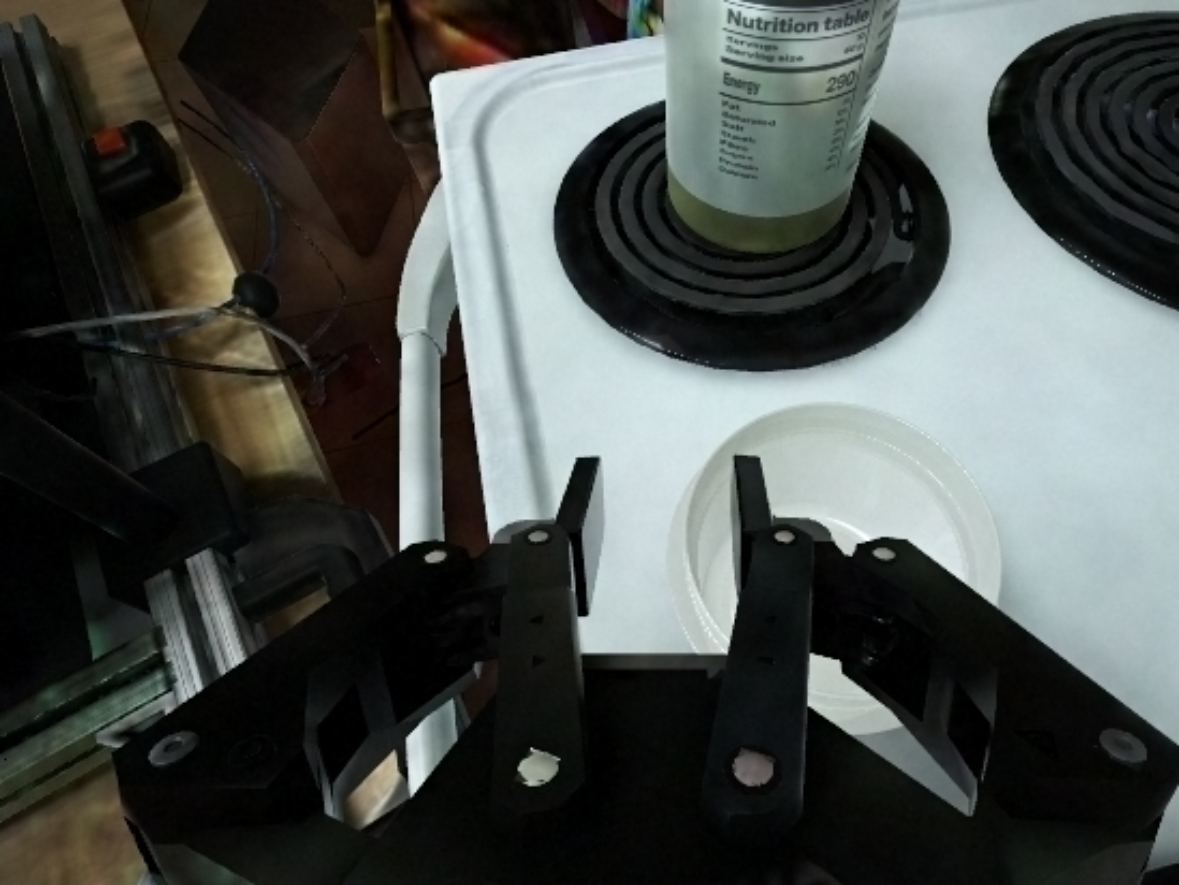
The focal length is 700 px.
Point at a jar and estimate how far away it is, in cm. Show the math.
Pixel: (769, 119)
Endpoints: (665, 82), (878, 82)
Span in pixels = 878 - 665 = 213 px
Real span ≈ 8.0 cm
Distance from the camera = focal length × real span / span in pixels = 700 × 8.0 / 213 = 26.3 cm
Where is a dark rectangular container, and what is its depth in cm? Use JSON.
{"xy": [355, 179], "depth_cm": 144.1}
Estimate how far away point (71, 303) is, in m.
0.490
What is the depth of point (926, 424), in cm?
28.6
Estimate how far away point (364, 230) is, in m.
1.486
